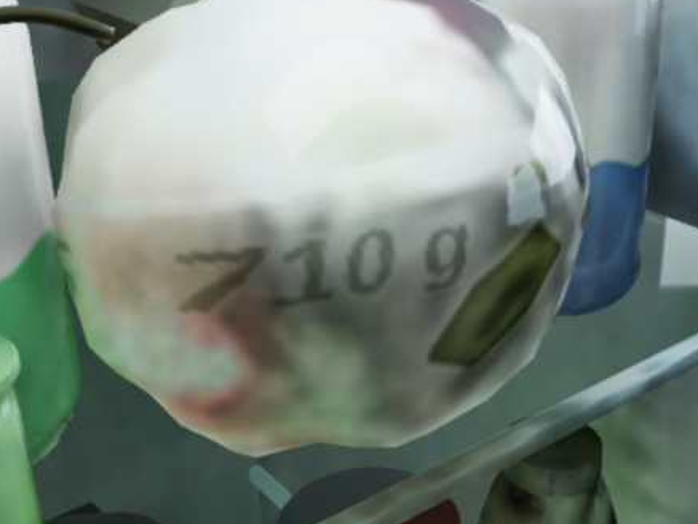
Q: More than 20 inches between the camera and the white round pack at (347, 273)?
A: No.
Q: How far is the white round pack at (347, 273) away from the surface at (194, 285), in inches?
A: 1.3 inches.
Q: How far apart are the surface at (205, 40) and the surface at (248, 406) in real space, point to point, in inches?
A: 3.2 inches.
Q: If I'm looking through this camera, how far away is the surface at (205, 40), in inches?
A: 9.0 inches.
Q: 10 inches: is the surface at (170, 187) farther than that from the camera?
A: No.
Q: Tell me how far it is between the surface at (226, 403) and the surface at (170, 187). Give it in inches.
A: 1.9 inches.
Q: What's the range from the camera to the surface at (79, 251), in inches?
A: 9.4 inches.
